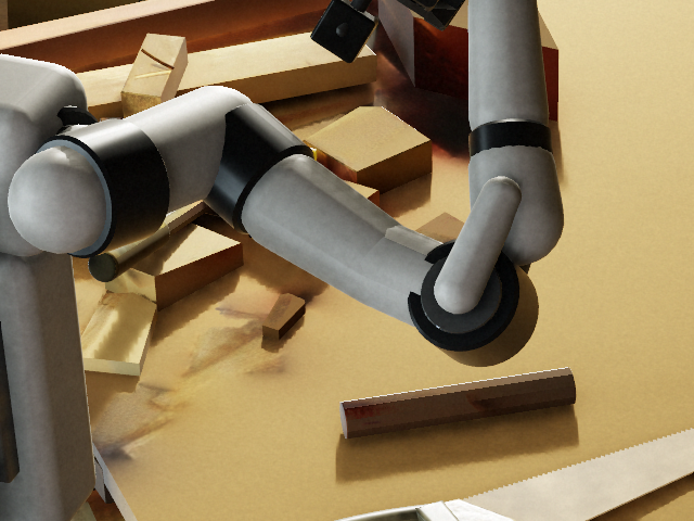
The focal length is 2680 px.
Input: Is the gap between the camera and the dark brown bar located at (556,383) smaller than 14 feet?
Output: yes
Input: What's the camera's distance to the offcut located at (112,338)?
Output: around 8.5 feet
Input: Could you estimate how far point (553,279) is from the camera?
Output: around 8.8 feet
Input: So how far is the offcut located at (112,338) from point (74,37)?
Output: around 1.9 feet
